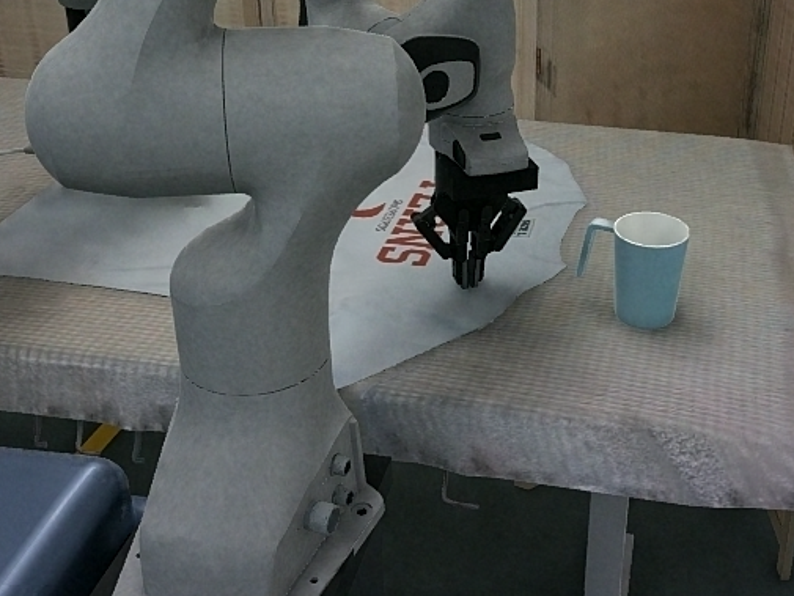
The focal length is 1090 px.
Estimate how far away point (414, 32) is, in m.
1.001
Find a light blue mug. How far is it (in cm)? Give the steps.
Pixel: (657, 283)
Endpoints: (619, 320), (641, 212)
Size in the image = sqrt((641 - 619)**2 + (320 - 212)**2) = 110 px
True size ~ 11.8 cm
Distance from the camera = focal length * true size / size in the image = 1090 * 11.8 / 110 = 116.9 cm
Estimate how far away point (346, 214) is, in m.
0.744
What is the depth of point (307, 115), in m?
0.685
